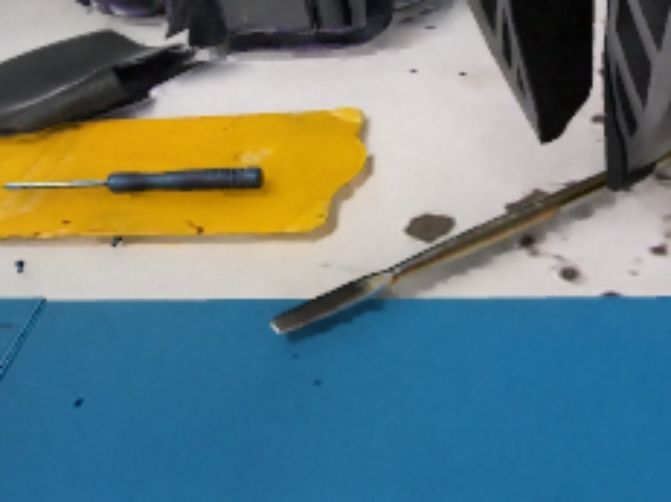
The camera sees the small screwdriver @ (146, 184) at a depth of 24.5 cm.
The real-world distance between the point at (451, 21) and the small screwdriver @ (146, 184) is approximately 15.2 cm.
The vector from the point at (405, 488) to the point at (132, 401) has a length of 5.9 cm.
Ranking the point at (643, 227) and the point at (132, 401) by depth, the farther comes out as the point at (643, 227).
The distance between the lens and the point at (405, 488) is 15.4 cm.
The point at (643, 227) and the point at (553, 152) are 4.2 cm apart.
